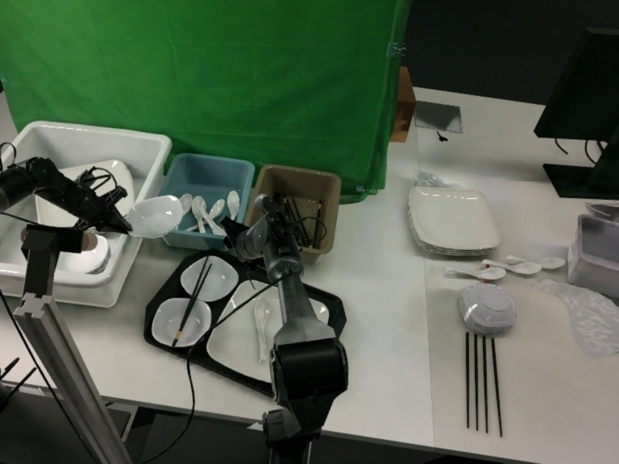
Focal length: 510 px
Prompt: What's the distance from my viewpoint to the white plate at (x=439, y=209) in feet? Answer in JSON.
Response: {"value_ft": 4.8}

Prompt: The white dish at (x=482, y=296) is how far from the camera in feet? Answer in JSON.
Response: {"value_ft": 4.0}

Prompt: Looking at this photo, what's the depth of the surface at (x=537, y=254) in feet? Answer in JSON.
Response: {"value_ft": 4.7}

Prompt: Which of these is closer to the viewer: the surface at (x=159, y=216) or the surface at (x=64, y=98)? Answer in JSON.
Response: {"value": "surface at (x=159, y=216)"}

Prompt: From where this photo was taken, how far away is the surface at (x=596, y=225) in feet? Answer in JSON.
Response: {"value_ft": 4.5}

